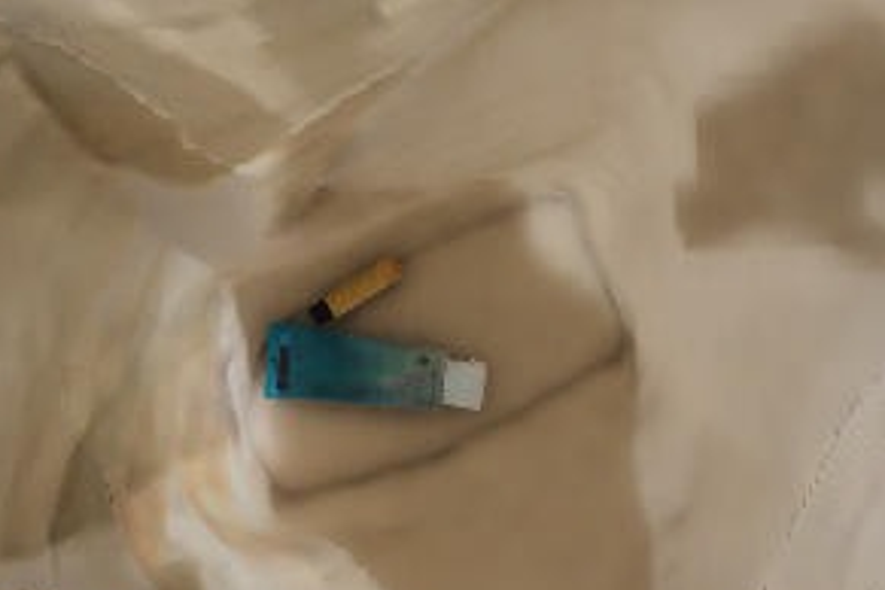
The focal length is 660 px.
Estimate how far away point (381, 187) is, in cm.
29.8
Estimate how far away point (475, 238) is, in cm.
45.0
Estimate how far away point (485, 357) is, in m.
0.456
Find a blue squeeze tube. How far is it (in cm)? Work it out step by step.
Position in the image: (305, 369)
Opposite edges: (268, 359), (443, 373)
Size in the image = √((443 - 268)² + (373 - 359)²) = 176 px
Actual size ≈ 12.0 cm
Distance from the camera = focal length × actual size / size in the image = 660 × 12.0 / 176 = 45.0 cm
